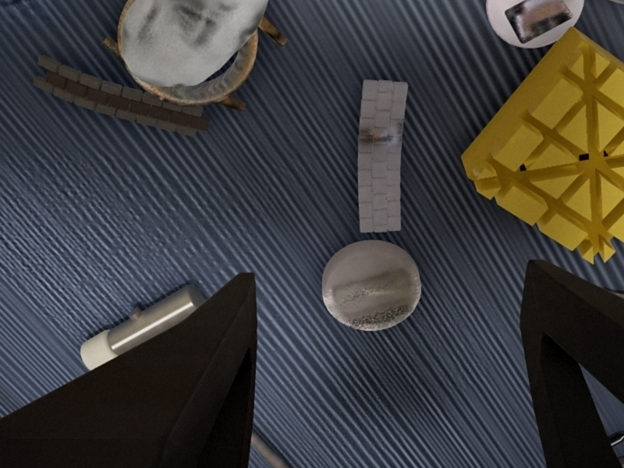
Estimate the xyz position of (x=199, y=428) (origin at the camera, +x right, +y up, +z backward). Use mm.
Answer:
(-13, -22, -102)

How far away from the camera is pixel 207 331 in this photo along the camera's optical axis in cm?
11.9

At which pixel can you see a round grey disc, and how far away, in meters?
(370, 268), 0.280 meters

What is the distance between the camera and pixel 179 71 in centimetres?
23.9

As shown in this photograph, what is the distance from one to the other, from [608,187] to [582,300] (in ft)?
0.445

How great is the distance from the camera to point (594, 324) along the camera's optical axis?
0.120m

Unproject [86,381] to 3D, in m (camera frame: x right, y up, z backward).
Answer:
(-0.025, -0.017, -0.100)

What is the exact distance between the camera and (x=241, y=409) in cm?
14.4

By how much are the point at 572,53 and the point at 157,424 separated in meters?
0.184

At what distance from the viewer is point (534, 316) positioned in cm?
15.0

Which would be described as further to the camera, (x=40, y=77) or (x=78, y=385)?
(x=40, y=77)

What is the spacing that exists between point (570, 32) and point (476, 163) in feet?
0.146

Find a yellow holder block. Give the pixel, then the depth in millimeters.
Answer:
(540,168), 255 millimeters

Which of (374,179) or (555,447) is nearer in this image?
(555,447)

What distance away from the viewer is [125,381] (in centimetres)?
10.0

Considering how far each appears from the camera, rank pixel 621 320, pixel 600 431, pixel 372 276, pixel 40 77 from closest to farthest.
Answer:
pixel 621 320 → pixel 600 431 → pixel 40 77 → pixel 372 276

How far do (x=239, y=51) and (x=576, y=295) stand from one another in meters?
0.143

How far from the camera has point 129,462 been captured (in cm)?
8.2

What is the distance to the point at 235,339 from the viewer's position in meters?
0.128
